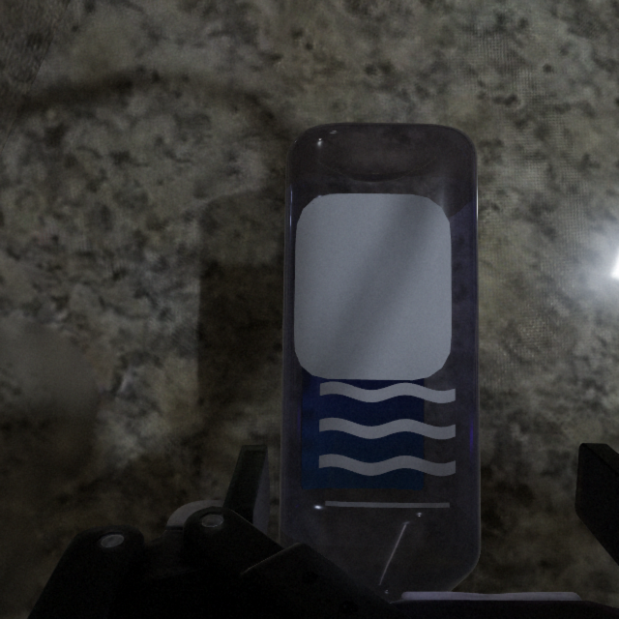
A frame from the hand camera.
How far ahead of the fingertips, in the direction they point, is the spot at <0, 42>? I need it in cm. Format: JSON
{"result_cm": 5.4}
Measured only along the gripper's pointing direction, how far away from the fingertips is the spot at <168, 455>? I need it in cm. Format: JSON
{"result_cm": 4.2}
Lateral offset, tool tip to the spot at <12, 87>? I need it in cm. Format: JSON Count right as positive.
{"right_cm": -14.9}
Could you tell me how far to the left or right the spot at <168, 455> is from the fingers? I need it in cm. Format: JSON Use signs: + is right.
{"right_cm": -8.7}
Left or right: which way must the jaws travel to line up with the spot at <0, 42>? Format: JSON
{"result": "left"}
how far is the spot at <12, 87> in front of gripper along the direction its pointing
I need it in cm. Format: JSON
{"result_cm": 6.6}
